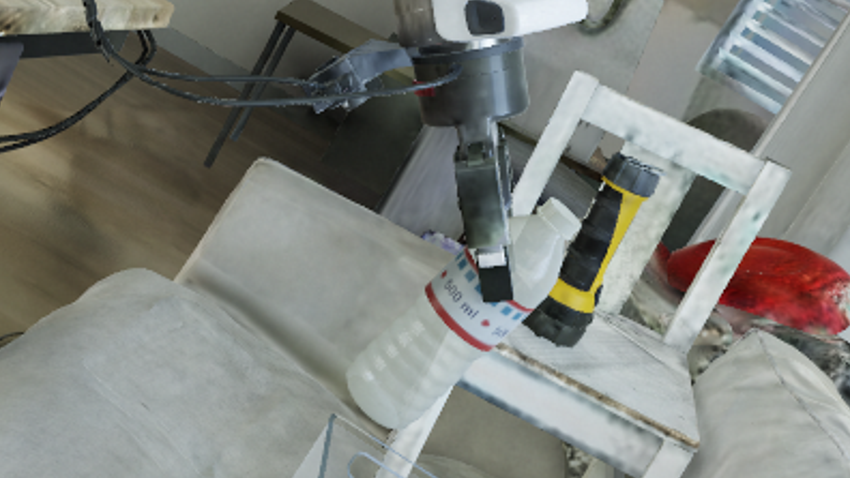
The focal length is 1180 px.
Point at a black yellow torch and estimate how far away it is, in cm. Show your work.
Location: (597, 245)
Edges: (547, 338), (629, 193)
Apparent size = sqrt((629 - 547)^2 + (338 - 193)^2) = 167 px
True size: about 17.0 cm
Distance = focal length * true size / apparent size = 1180 * 17.0 / 167 = 120.1 cm
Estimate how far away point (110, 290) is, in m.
1.426
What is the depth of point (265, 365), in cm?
143.9
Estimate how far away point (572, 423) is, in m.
1.158
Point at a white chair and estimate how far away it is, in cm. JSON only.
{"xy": [636, 386], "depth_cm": 119.8}
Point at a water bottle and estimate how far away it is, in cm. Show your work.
Location: (426, 371)
Edges: (365, 412), (550, 227)
Apparent size = sqrt((550 - 365)^2 + (412 - 227)^2) = 262 px
True size: about 18.7 cm
Distance = focal length * true size / apparent size = 1180 * 18.7 / 262 = 84.2 cm
